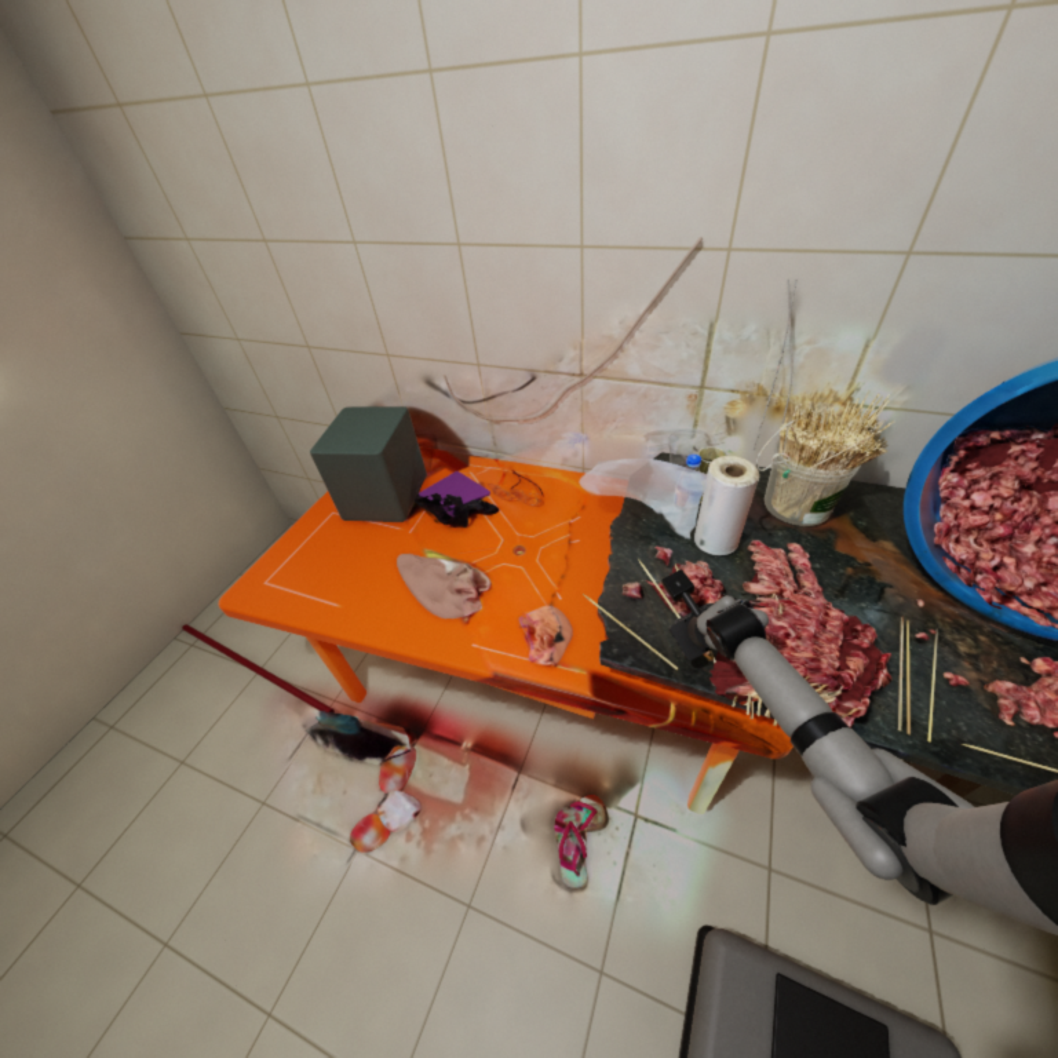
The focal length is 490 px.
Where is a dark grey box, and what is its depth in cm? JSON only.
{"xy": [362, 474], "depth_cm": 128.4}
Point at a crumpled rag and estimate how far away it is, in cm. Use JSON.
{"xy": [448, 591], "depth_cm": 116.7}
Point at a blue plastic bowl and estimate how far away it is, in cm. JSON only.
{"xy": [1020, 411], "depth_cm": 93.0}
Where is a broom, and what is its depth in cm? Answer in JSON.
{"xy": [345, 741], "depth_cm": 160.1}
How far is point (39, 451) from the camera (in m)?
1.491
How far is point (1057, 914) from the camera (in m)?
0.277
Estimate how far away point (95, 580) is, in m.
1.705
